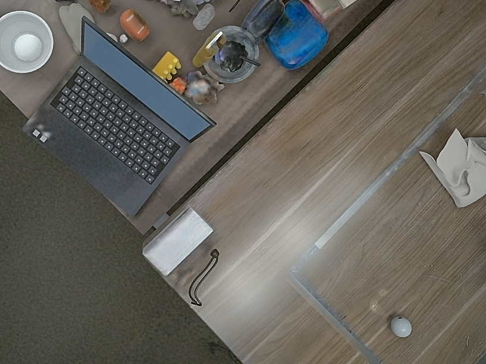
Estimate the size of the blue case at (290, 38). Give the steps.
Physical size ≈ 13.2 cm
Endpoints: (272, 56), (314, 16)
Size in the image = √((314 − 272)² + (56 − 16)²) = 58 px
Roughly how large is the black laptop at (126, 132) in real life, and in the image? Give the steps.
Physical size ≈ 32.6 cm
Endpoints: (61, 79), (170, 168)
Size in the image = √((170 − 61)² + (168 − 79)²) = 141 px
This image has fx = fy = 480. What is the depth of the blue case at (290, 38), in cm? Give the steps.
Depth = focal length × physical size ÷ size in the image = 480 × 13.2 ÷ 58 = 109.2 cm
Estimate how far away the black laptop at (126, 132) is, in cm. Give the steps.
Depth = focal length × physical size ÷ size in the image = 480 × 32.6 ÷ 141 = 111.0 cm
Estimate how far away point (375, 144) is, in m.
1.092
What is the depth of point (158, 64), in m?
1.093
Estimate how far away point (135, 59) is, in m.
0.912
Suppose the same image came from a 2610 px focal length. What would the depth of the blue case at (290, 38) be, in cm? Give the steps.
Depth = focal length × physical size ÷ size in the image = 2610 × 13.2 ÷ 58 = 594.0 cm
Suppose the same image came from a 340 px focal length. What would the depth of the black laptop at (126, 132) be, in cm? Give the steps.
Depth = focal length × physical size ÷ size in the image = 340 × 32.6 ÷ 141 = 78.6 cm
